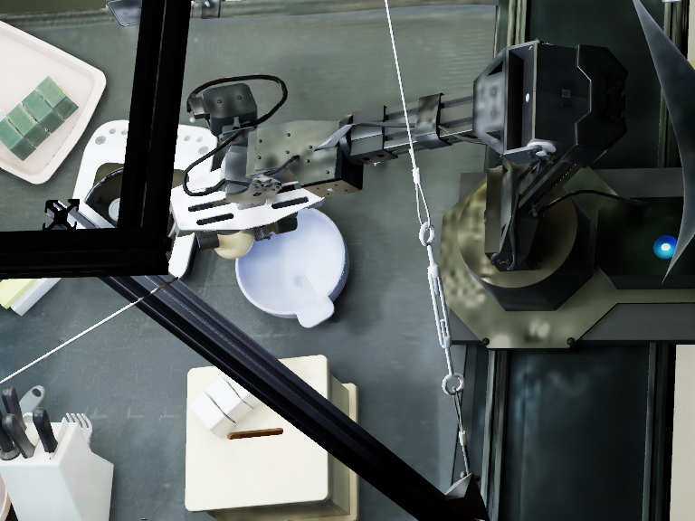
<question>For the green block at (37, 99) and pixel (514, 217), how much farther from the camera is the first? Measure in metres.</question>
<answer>Roughly 0.42 m</answer>
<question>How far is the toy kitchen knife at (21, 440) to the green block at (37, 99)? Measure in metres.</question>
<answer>Roughly 0.45 m</answer>
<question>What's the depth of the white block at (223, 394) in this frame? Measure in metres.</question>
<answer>Roughly 2.49 m</answer>
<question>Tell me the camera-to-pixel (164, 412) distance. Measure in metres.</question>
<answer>Roughly 2.67 m</answer>
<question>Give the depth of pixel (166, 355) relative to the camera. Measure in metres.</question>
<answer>Roughly 2.70 m</answer>
